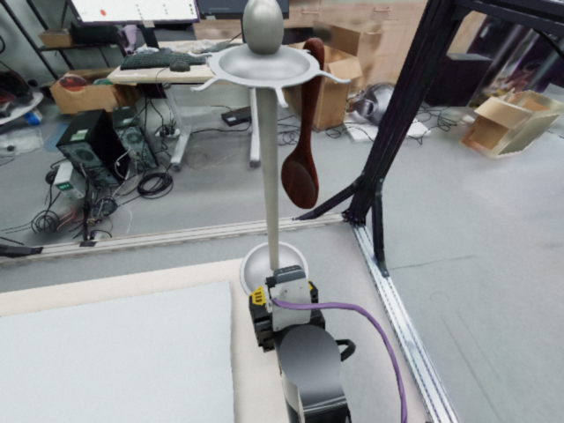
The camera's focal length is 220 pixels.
> Find the depth of the silver metal stand at pixel (x=240, y=69). I need it in centimeters.
~15.7 cm
> Measure the straight-line distance from the silver metal stand at pixel (x=240, y=69) to the brown wooden spoon at pixel (x=295, y=166). I need it in centimeters.
~16.8 cm
> What's the depth of the brown wooden spoon at pixel (x=295, y=166) in this frame? I need it in centimeters.
~31.3 cm
> How far from the camera would you say point (x=92, y=282) is? I need it in centimeters.
~46.7 cm
> What's the spatial distance between point (x=448, y=15) and point (x=198, y=63)? I need it in centimeters.
~113.3 cm
